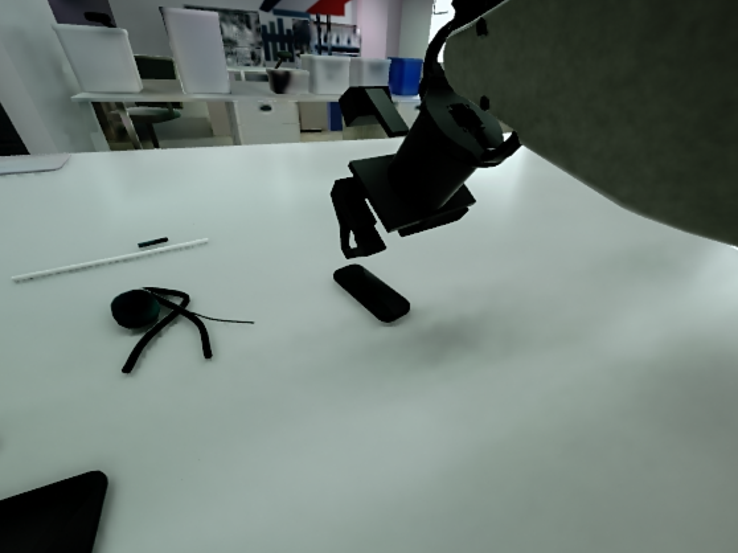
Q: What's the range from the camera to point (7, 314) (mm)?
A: 340 millimetres.
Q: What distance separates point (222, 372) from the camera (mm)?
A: 289 millimetres.
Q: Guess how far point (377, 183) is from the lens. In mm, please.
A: 244 millimetres.
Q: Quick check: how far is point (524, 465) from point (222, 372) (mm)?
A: 263 millimetres.
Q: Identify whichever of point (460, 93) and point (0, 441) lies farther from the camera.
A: Point (0, 441).
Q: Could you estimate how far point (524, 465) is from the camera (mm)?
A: 231 millimetres.
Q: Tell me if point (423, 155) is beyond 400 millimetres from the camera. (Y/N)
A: N.
